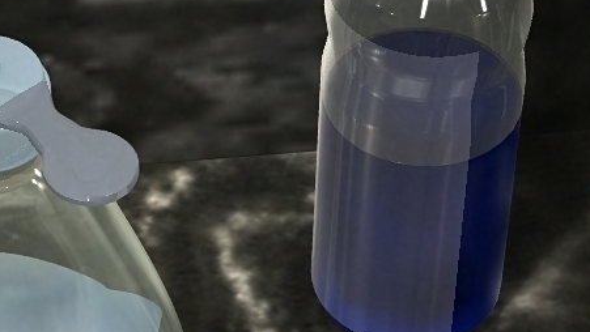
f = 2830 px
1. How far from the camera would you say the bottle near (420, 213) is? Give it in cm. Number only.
87.2
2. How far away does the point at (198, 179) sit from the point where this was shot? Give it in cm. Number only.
97.8
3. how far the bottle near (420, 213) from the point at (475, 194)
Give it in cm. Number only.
1.8
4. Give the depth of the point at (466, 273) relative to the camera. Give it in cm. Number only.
90.0
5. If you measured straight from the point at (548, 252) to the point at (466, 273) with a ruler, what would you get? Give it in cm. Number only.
6.6
